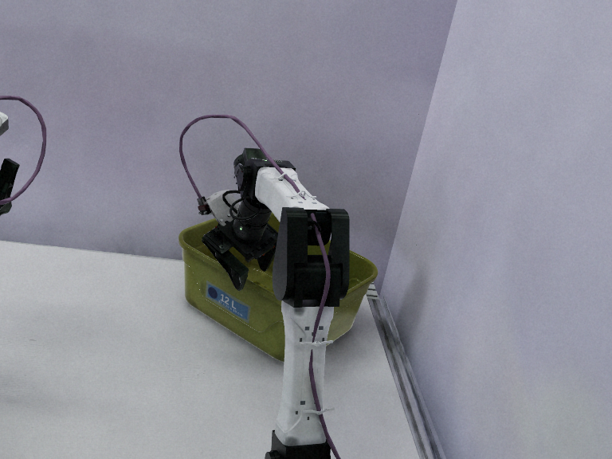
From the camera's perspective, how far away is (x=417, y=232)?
153.5cm

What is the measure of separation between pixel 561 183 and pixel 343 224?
31.4 centimetres

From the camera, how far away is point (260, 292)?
1291 mm

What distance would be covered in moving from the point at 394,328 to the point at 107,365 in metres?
0.677

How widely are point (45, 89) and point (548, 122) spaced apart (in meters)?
1.030

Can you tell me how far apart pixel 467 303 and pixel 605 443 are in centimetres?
44.2

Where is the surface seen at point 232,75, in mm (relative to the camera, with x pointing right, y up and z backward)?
(-161, 336, -1473)

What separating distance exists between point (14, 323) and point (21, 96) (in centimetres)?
49.9

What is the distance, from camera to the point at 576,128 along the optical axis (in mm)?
939

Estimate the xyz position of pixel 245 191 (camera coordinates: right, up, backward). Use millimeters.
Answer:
(-101, 63, -1116)

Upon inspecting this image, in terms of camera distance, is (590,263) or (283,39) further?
(283,39)

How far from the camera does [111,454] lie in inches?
41.80

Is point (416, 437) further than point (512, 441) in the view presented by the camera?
Yes

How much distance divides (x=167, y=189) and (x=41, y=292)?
36.5 cm

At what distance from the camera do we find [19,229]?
159.1cm

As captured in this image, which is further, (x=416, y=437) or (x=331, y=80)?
(x=331, y=80)

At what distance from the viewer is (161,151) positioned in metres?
1.536

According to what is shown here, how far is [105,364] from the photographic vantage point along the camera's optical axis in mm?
1250

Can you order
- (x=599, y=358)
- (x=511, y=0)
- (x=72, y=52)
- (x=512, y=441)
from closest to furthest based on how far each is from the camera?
1. (x=599, y=358)
2. (x=512, y=441)
3. (x=511, y=0)
4. (x=72, y=52)

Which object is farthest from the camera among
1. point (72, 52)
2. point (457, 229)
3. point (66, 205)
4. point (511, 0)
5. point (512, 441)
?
point (66, 205)

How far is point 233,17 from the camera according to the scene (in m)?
1.419

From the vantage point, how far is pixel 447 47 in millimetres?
1474

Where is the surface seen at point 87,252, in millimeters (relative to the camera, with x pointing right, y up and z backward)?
(-521, -54, -1595)
